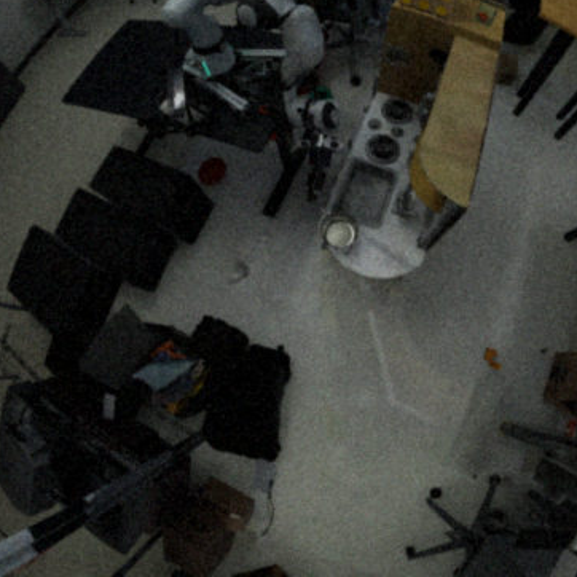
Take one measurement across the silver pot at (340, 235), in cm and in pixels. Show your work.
Real size ≈ 13.5 cm
Edges: (328, 246), (350, 214)
Size in the image = √((350 − 328)² + (246 − 214)²) = 39 px
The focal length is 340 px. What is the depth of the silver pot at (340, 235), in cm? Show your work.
Distance from the camera = focal length × real size / size in the image = 340 × 13.5 / 39 = 117.7 cm
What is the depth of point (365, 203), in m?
1.280
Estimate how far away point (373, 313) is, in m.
1.695
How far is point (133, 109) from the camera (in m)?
1.146
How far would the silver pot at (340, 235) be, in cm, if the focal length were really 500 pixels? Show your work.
Distance from the camera = focal length × real size / size in the image = 500 × 13.5 / 39 = 173.1 cm
